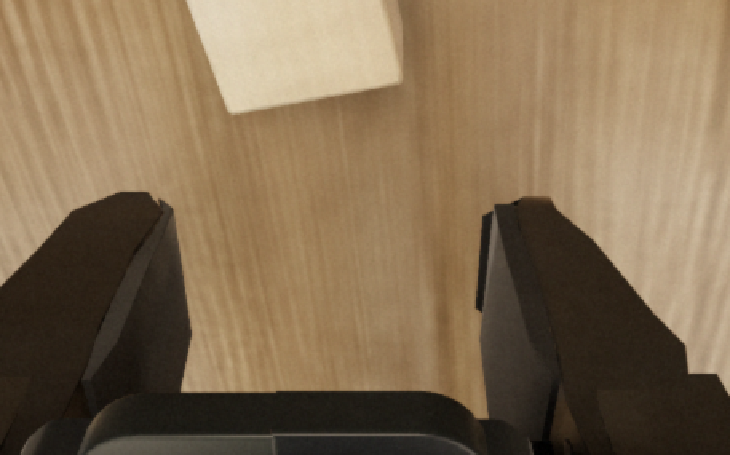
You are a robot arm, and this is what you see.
viewer distance to pixel (622, 192) (centimetres): 16.9
range to pixel (237, 281) (centimetres): 18.7
pixel (361, 289) vs pixel (630, 385) farther: pixel (361, 289)
